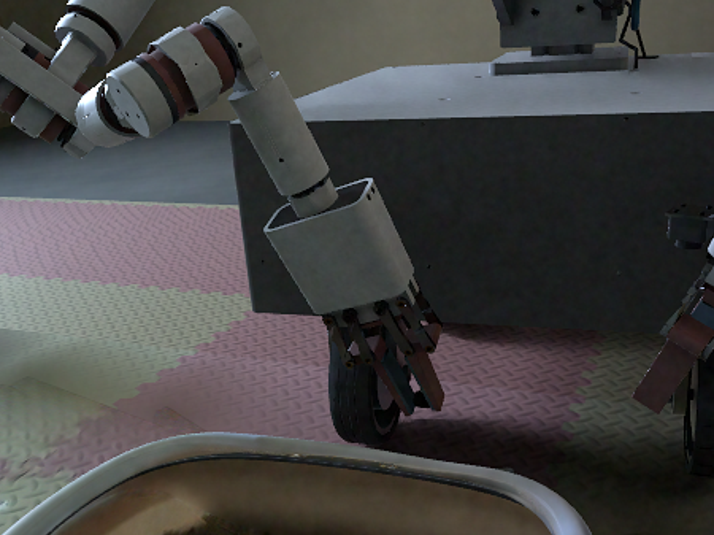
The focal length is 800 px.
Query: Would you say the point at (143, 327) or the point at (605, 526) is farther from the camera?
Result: point at (143, 327)
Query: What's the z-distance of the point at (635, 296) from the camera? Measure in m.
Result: 0.694
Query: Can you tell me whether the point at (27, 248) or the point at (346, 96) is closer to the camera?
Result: point at (346, 96)
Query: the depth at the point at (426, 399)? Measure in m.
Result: 0.658
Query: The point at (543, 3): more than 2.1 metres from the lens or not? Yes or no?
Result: No.
